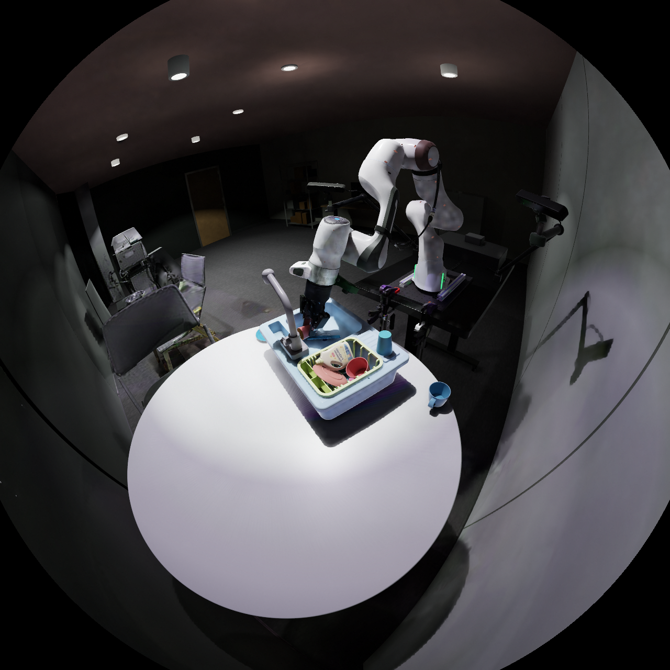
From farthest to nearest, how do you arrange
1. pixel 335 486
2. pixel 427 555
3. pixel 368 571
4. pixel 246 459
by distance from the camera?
pixel 427 555 → pixel 246 459 → pixel 335 486 → pixel 368 571

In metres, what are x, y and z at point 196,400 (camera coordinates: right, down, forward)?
(-0.411, 0.195, 0.672)

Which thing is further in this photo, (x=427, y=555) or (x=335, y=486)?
(x=427, y=555)

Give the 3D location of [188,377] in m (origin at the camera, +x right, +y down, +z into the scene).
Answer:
(-0.486, 0.141, 0.750)

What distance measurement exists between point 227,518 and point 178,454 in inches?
8.92

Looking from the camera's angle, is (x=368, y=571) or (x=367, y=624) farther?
(x=367, y=624)

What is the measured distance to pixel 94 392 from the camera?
131.9 centimetres

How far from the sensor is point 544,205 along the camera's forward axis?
420 millimetres

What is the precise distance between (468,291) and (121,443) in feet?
7.861

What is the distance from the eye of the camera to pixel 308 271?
2.194 feet

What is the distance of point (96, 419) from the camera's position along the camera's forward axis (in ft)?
3.545

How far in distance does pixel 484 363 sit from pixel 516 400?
24.75 inches

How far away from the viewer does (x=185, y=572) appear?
293mm

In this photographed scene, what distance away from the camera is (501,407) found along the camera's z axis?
1700mm

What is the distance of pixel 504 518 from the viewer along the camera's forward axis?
2.149ft

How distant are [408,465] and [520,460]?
2.746 feet

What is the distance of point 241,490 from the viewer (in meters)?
0.463
